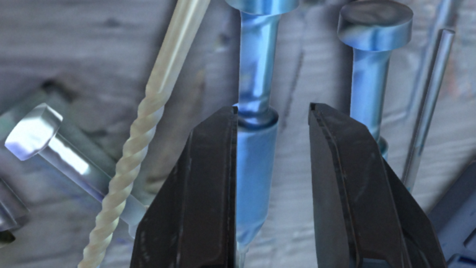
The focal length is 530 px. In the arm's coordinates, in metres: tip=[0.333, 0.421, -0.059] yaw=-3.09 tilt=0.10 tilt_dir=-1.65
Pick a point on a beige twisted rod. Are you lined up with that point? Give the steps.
Beige twisted rod: at (168, 66)
Going straight down, the gripper lands at: (269, 81)
Error right in the picture ≈ -0.027 m
Error up in the picture ≈ 0.003 m
Picture right, in the arm's axes = (cos(yaw), sin(yaw)) = (cos(-3.09), sin(-3.09)) = (-0.999, -0.052)
Picture up, in the arm's axes = (-sin(yaw), cos(yaw)) = (0.052, -0.999)
Move = error right × picture right + error up × picture up = -0.027 × (-0.999, -0.052) + 0.003 × (0.052, -0.999) = (0.027, -0.002) m
Goal = tip + move = (0.333, 0.421) + (0.027, -0.002) = (0.360, 0.419) m
Distance to move = √(0.027² + (-0.002)²) = 0.027 m
Lined up (within 0.02 m)? 0.027 ≥ 0.02, so no
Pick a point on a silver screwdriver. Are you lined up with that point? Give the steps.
Silver screwdriver: at (83, 170)
Going straight down, the gripper lands at: (269, 81)
Error right in the picture ≈ -0.053 m
Error up in the picture ≈ -0.029 m
Picture right, in the arm's axes = (cos(yaw), sin(yaw)) = (cos(-3.09), sin(-3.09)) = (-0.999, -0.052)
Picture up, in the arm's axes = (-sin(yaw), cos(yaw)) = (0.052, -0.999)
Move = error right × picture right + error up × picture up = -0.053 × (-0.999, -0.052) + (-0.029) × (0.052, -0.999) = (0.051, 0.032) m
Goal = tip + move = (0.333, 0.421) + (0.051, 0.032) = (0.384, 0.453) m
Distance to move = √(0.051² + 0.032²) = 0.060 m
Lined up (within 0.02 m)? 0.060 ≥ 0.02, so no
